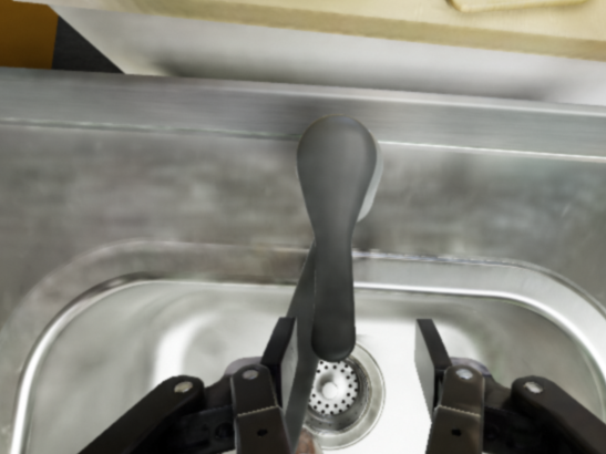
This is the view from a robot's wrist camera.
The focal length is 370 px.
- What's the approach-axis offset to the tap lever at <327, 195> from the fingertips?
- 1.8 cm.
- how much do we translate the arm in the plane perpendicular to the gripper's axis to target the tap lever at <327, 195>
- 1.2 cm left, 5.9 cm up.
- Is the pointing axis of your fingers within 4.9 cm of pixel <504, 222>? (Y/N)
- N.
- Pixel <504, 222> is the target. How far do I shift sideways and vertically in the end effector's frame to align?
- 11.2 cm right, 2.5 cm up.
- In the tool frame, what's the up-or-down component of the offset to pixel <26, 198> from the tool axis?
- 4.3 cm up.
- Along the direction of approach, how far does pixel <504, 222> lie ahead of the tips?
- 12.2 cm.
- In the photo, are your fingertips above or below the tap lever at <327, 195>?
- Below.
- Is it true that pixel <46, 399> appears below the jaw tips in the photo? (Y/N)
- Y.
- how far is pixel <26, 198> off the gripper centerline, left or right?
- 23.9 cm left.
